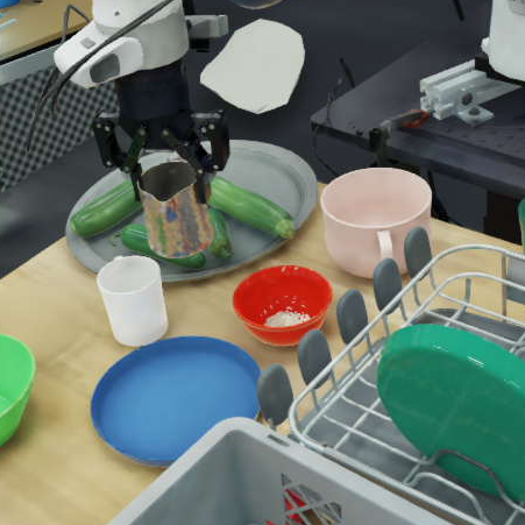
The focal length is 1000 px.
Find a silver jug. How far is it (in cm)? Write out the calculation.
Position in the image: (189, 218)
Opposite edges: (157, 164), (188, 256)
Apparent span = √((188 − 157)² + (256 − 164)²) = 97 px
Real span ≈ 10.9 cm
Depth = focal length × real span ÷ apparent span = 1000 × 10.9 ÷ 97 = 112.4 cm
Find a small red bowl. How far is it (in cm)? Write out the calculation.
Position in the image: (257, 295)
Opposite edges: (245, 328), (323, 276)
Apparent span = √((323 − 245)² + (328 − 276)²) = 94 px
Real span ≈ 10.9 cm
Depth = focal length × real span ÷ apparent span = 1000 × 10.9 ÷ 94 = 116.0 cm
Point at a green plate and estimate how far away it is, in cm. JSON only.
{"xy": [482, 387], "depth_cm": 76.2}
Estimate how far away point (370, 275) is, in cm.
116.8
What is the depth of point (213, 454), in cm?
85.0
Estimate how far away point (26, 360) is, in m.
1.08
